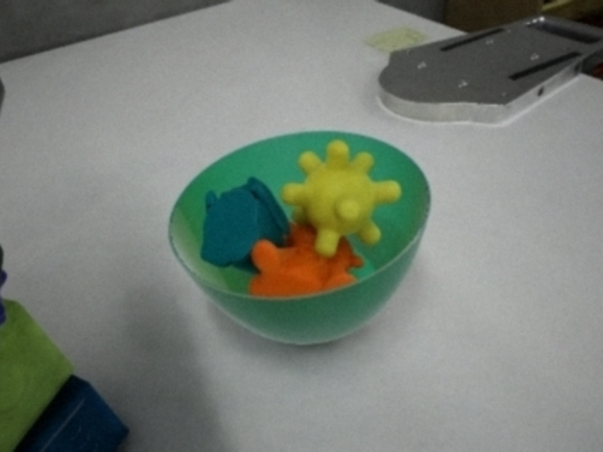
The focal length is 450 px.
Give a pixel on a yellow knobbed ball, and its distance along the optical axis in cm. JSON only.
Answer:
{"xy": [331, 199], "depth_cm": 26.2}

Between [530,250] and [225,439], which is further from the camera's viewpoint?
[530,250]

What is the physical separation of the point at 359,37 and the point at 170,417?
0.597m

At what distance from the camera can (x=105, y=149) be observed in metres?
0.516

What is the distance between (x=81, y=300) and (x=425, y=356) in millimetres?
252

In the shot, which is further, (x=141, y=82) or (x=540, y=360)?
(x=141, y=82)

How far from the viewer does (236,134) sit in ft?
1.633

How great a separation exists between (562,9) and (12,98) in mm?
1121

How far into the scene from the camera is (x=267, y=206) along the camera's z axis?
0.278 metres

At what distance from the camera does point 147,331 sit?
0.306 meters

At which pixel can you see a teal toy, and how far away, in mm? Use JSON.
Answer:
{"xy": [235, 212], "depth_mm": 273}

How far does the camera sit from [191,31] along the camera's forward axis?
815 mm

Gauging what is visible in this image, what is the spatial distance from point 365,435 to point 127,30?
90.1cm

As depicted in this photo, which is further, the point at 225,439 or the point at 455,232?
the point at 455,232

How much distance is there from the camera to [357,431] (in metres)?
0.235

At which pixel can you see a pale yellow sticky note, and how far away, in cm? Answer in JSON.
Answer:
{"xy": [406, 38], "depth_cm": 63.6}

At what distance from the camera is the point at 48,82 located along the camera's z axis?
28.19 inches

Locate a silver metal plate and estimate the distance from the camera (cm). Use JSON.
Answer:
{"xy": [528, 74], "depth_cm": 46.5}

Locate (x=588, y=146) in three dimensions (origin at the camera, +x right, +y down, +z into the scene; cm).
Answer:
(25.3, -7.0, 39.3)

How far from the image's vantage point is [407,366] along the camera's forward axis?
0.851 ft

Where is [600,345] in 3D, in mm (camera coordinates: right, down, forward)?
(170, 68, 253)
